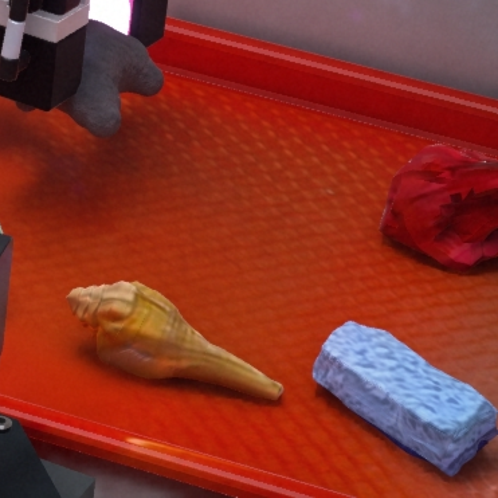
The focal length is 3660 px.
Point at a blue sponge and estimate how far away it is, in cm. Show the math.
Location: (419, 397)
Edges: (323, 344), (482, 448)
Apparent span = sqrt((482 - 323)**2 + (448 - 344)**2) = 190 px
Real span ~ 7.0 cm
Depth = focal length * real span / apparent span = 3660 * 7.0 / 190 = 134.8 cm
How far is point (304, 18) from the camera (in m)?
1.543
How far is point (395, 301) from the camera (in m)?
1.409
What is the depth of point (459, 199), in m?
1.429
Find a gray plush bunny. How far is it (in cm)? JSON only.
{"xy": [95, 114], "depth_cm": 143.2}
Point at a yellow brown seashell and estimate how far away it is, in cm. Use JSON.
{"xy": [118, 314], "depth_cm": 134.1}
